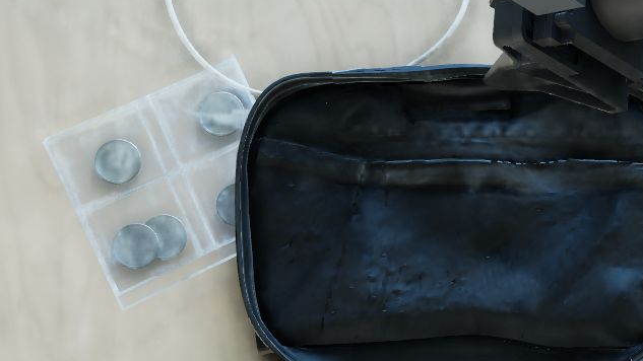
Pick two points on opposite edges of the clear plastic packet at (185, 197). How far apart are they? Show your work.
Actual size ≈ 9.9 cm
Edges: (138, 98), (217, 265)
Size in the image = √((217 − 138)² + (265 − 98)²) = 185 px
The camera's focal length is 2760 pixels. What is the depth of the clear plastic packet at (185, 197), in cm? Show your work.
Distance = focal length × actual size / size in the image = 2760 × 9.9 / 185 = 147.7 cm
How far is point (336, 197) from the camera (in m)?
1.41
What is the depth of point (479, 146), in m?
1.41
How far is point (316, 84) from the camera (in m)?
1.42
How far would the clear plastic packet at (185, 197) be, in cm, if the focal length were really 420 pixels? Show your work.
Distance = focal length × actual size / size in the image = 420 × 9.9 / 185 = 22.5 cm
